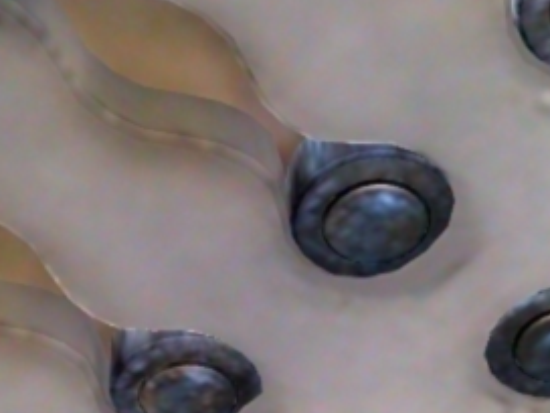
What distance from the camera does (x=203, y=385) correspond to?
13.0cm

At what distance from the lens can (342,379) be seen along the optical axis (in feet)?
0.430

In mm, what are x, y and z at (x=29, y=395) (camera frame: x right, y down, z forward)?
(-19, 15, 130)

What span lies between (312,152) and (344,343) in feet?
0.055

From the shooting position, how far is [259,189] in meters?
0.119

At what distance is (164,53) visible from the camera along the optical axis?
0.119 m

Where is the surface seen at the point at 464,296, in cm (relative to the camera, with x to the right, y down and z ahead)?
(1.4, 0.7, 12.6)

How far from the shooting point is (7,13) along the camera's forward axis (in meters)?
0.109

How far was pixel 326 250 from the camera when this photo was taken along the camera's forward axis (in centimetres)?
12.3

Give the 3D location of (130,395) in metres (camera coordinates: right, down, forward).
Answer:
(-0.011, 0.015, 0.131)

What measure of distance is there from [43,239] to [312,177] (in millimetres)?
20

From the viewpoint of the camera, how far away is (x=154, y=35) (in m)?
0.118

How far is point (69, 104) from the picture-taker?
114 mm

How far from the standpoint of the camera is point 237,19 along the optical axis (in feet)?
0.362
